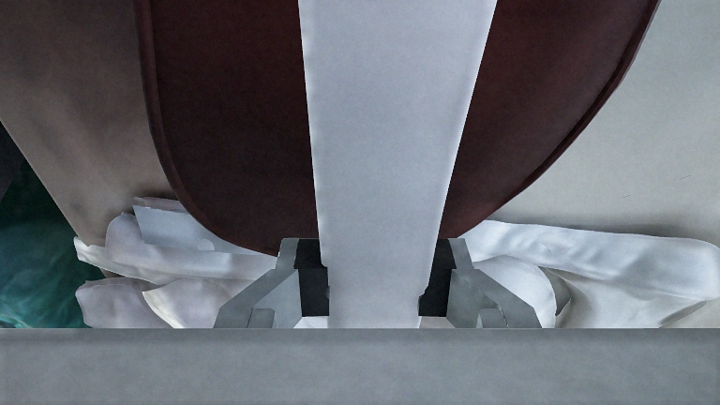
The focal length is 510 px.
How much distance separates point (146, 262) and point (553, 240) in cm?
29.6

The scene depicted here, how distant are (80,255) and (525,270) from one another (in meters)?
0.341

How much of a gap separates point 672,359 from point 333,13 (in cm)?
9.1

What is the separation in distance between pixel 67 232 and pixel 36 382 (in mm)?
485

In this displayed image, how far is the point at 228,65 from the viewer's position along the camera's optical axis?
15.9cm

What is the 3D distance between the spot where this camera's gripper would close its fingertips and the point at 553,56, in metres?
0.086

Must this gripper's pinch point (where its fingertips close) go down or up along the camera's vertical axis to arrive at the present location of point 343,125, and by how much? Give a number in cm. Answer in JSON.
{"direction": "up", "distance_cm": 3.0}

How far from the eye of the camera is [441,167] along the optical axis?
10.1cm

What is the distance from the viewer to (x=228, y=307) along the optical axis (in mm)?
124

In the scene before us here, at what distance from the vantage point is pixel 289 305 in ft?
0.458

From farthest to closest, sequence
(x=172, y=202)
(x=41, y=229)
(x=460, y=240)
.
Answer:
(x=41, y=229), (x=172, y=202), (x=460, y=240)

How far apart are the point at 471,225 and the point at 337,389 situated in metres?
0.155

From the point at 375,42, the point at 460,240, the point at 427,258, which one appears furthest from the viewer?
the point at 460,240

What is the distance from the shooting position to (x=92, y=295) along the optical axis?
1.322 feet

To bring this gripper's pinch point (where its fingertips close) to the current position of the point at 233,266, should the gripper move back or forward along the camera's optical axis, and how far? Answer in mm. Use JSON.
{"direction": "forward", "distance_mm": 213}

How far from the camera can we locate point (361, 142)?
9.7 centimetres

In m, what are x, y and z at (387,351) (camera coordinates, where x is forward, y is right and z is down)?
(0.101, 0.006, 0.030)

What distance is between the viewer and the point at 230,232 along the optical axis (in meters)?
0.241

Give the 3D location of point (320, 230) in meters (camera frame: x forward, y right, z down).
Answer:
(0.126, -0.010, 0.007)

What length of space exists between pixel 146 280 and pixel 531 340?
0.363 metres

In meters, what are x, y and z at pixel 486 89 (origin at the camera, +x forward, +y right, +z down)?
(0.171, 0.043, -0.038)

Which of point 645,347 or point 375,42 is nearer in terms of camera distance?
point 375,42

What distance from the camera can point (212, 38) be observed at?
15.2 cm

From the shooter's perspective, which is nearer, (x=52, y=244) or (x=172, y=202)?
(x=172, y=202)

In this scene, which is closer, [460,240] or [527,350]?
[527,350]

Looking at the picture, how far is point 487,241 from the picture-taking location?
36.0 cm

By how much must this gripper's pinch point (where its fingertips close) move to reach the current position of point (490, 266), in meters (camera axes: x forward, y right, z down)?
(0.222, 0.094, 0.032)
